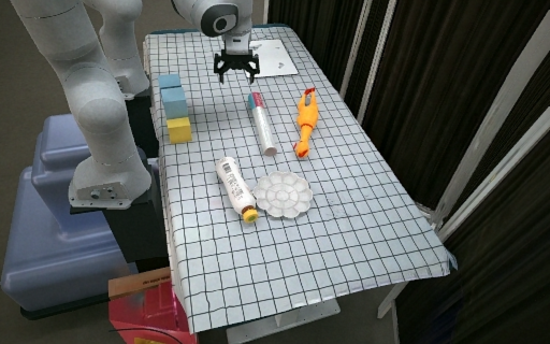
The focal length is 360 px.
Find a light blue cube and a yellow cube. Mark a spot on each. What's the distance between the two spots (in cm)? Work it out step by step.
Light blue cube: pixel (176, 110), depth ≈ 113.7 cm
Yellow cube: pixel (184, 132), depth ≈ 116.2 cm
Difference in the image plane ≈ 7.1 cm
Depth difference = 116.2 - 113.7 = 2.5 cm
Distance = √(difference in the image plane² + depth difference²) = √(7.1² + 2.5²) = 7.5 cm
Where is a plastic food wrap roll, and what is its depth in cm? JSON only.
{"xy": [263, 132], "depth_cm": 118.8}
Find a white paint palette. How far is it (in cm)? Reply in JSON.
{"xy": [275, 194], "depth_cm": 106.8}
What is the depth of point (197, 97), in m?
1.357
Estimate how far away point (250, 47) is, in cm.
162.0
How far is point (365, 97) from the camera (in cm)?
152.9
